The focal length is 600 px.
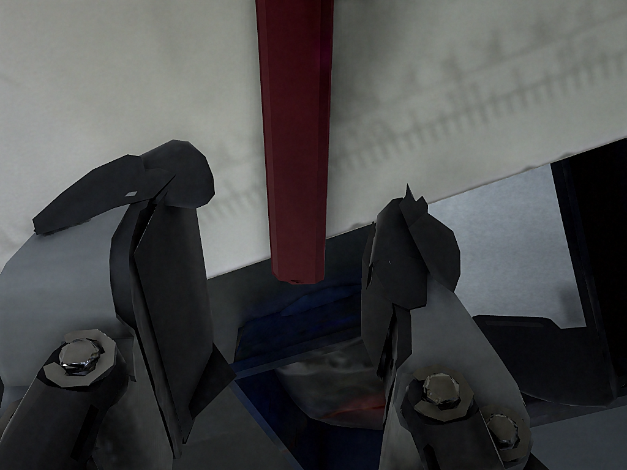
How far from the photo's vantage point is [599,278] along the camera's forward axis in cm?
77.8

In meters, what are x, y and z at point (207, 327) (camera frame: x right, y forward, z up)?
(-0.022, 0.123, -0.019)

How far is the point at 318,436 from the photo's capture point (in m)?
1.329

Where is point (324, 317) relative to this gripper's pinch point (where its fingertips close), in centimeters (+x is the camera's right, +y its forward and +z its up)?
(2.5, 94.1, -14.9)

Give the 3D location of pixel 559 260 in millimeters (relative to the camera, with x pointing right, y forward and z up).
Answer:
(244, 594, -25)

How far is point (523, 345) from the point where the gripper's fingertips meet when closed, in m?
0.624

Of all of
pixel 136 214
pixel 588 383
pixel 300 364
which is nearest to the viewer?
pixel 136 214

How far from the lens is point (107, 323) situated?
0.274 feet

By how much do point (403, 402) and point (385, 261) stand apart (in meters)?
0.032

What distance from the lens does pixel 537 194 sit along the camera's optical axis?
0.546 meters

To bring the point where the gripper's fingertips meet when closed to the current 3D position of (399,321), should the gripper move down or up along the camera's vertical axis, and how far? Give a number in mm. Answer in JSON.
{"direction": "down", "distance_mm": 17}

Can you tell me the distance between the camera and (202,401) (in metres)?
0.121

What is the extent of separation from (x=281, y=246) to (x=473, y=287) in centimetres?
51.5

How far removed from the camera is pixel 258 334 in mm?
1110

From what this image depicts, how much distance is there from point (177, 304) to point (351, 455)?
127.2 cm

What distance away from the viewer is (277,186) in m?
0.147

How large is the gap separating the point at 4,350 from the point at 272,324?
1.045m

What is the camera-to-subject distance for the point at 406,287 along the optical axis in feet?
0.346

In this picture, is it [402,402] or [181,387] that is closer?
[402,402]

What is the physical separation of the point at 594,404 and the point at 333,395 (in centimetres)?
54.6

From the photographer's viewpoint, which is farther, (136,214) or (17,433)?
(136,214)

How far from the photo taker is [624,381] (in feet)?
2.649

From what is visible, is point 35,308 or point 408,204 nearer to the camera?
point 35,308

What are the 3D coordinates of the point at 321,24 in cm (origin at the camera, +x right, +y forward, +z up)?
(0.1, 11.6, 4.1)

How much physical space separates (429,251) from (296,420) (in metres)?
1.197

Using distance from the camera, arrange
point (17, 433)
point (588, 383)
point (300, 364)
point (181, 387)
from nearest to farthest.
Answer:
point (17, 433)
point (181, 387)
point (588, 383)
point (300, 364)

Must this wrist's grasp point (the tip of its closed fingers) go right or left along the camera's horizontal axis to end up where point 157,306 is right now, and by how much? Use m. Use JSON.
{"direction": "left", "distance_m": 0.020}
